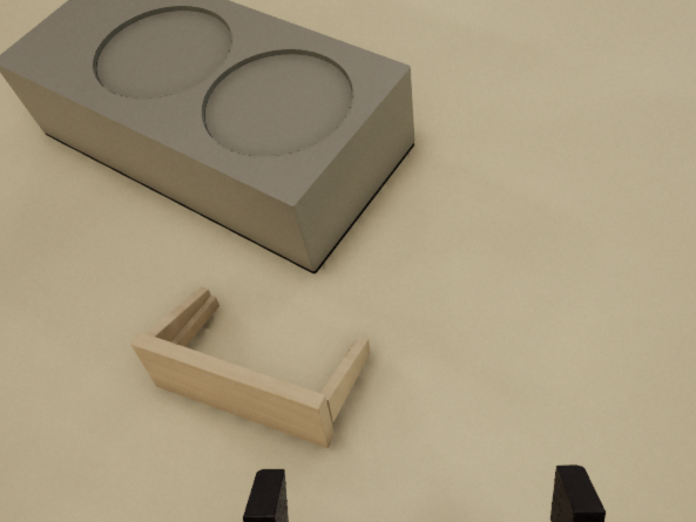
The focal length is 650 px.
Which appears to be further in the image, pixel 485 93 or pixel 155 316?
pixel 485 93

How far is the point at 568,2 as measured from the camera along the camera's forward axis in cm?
50.1

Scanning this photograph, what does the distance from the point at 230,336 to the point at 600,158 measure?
25.7 cm

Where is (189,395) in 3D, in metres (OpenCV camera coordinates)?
(-0.084, 0.072, 0.352)

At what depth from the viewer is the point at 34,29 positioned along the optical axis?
447 millimetres

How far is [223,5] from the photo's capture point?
0.438 meters

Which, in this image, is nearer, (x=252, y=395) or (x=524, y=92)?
(x=252, y=395)

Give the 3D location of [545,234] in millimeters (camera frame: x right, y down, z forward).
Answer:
(119, -16, 386)

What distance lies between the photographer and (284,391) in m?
0.305

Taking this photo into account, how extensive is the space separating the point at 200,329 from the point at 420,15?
1.008ft

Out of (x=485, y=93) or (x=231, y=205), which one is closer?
(x=231, y=205)

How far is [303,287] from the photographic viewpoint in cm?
38.7

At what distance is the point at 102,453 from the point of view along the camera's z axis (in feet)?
1.139

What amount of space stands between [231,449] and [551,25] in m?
0.383

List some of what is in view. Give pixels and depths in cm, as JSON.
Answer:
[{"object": "grey box", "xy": [245, 160], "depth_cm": 35.8}, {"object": "small wooden holder", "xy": [160, 352], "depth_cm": 32.5}]

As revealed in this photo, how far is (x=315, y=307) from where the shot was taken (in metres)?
0.379

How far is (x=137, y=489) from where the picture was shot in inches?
13.15

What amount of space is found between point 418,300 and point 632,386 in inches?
4.81
